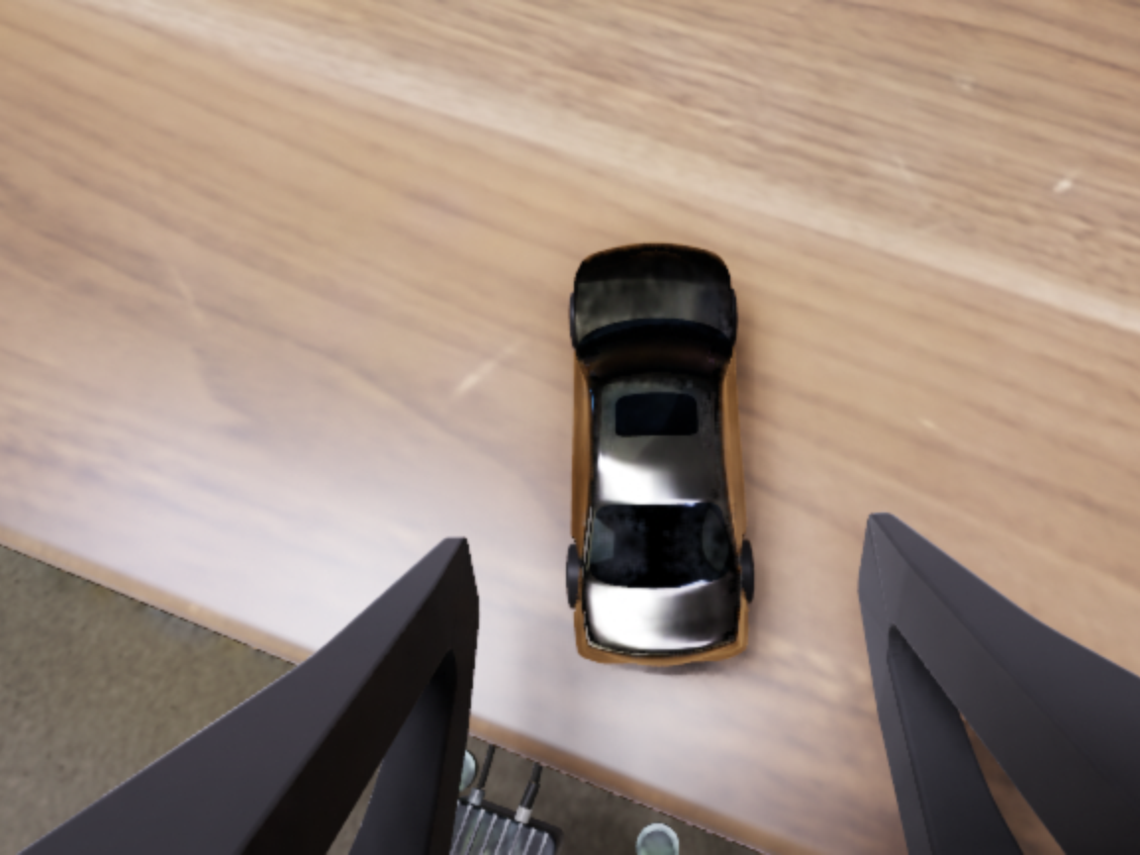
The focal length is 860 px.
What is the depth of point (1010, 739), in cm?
7.2
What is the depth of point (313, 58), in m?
0.18
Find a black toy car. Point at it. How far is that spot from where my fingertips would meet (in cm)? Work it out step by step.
Where the fingertips would meet: pixel (666, 561), depth ≈ 11.6 cm
Black toy car: pixel (675, 434), depth ≈ 13.0 cm
Ahead = object depth - fingertip depth = 13.0 - 11.6 = 1.4 cm
Right of the fingertips ≈ 0.1 cm
Down from the fingertips ≈ -1.7 cm
Distance = √(ahead² + right² + down²) = √(1.4² + 0.1² + (-1.7)²) = 2.2 cm
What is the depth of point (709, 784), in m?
0.13
